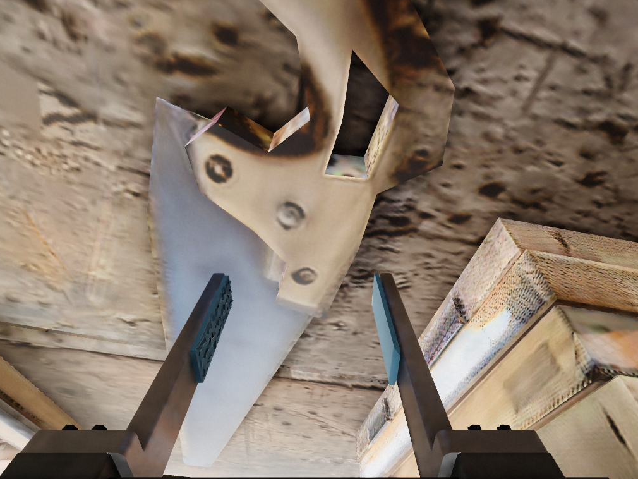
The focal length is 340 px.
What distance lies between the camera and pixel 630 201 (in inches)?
6.55

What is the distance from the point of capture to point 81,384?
0.997ft

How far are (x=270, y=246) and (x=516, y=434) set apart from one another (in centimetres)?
11.6

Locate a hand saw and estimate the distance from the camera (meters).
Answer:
(239, 229), 0.173 meters

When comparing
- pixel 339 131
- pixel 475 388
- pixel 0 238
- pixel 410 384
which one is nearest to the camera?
pixel 410 384

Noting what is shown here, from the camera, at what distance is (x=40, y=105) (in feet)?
0.47

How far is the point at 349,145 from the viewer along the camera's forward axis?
152mm

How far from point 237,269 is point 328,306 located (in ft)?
0.18

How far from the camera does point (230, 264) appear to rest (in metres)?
0.19

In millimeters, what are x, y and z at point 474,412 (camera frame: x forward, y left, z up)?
(171, -79, -88)

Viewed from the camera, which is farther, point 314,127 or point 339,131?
point 339,131

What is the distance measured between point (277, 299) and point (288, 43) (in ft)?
0.41

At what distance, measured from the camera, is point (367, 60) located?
110mm

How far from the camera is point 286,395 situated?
305mm

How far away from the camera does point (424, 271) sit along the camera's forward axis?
201 millimetres

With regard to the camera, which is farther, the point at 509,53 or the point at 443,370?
the point at 443,370

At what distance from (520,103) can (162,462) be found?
184 millimetres

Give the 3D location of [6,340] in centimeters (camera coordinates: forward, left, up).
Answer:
(26.2, 24.3, -7.8)
